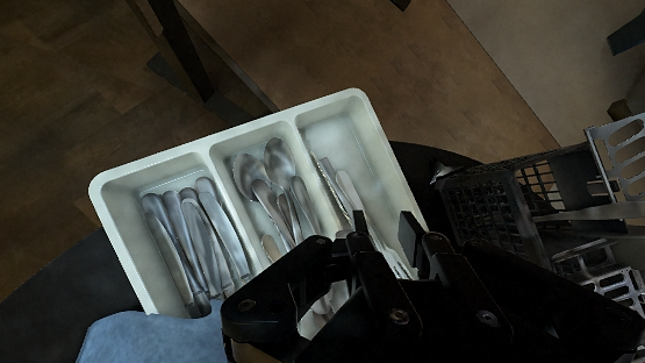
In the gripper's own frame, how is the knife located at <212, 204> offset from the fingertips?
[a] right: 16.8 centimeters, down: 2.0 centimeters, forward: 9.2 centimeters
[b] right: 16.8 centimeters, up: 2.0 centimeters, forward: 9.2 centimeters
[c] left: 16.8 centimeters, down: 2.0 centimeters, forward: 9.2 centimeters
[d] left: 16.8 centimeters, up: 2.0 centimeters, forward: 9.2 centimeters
[c]
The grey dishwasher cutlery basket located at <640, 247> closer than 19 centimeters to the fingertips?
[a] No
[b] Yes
[a]
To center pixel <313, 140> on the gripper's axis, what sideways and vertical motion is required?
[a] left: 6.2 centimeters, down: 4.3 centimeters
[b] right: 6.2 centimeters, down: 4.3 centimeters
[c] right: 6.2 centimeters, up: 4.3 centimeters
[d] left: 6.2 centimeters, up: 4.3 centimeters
[d]
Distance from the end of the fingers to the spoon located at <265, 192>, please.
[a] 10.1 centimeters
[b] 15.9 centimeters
[b]
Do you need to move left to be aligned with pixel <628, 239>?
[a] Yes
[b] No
[b]
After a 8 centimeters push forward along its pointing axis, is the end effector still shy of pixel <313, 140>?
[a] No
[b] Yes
[b]
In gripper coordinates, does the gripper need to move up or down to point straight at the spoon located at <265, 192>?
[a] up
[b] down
[b]
